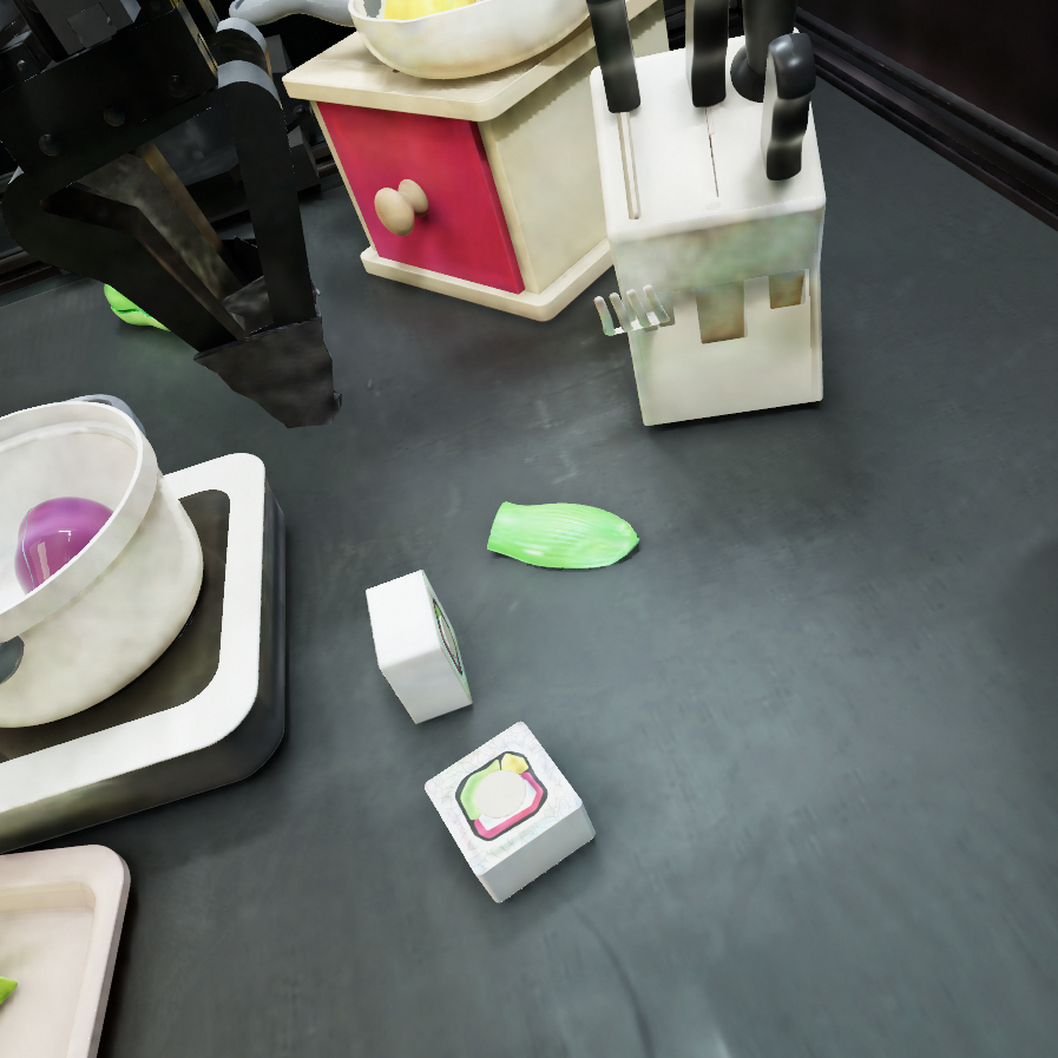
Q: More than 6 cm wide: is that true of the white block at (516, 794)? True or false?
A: False
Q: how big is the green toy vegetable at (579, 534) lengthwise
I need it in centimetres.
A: 6.0 cm
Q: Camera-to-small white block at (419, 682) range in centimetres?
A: 30.0 cm
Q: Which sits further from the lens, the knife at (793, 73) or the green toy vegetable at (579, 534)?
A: The green toy vegetable
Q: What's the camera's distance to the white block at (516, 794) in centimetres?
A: 26.6 cm
